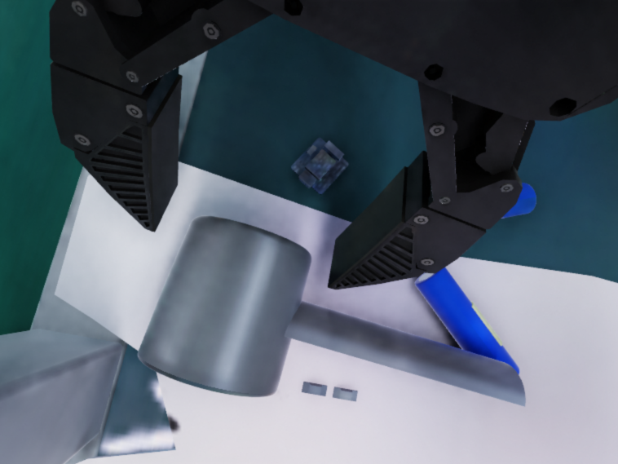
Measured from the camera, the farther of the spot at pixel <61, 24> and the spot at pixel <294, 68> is the spot at pixel <294, 68>.
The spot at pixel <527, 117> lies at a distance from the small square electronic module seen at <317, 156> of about 153 mm.
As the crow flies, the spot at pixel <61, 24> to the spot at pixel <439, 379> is 176 mm.
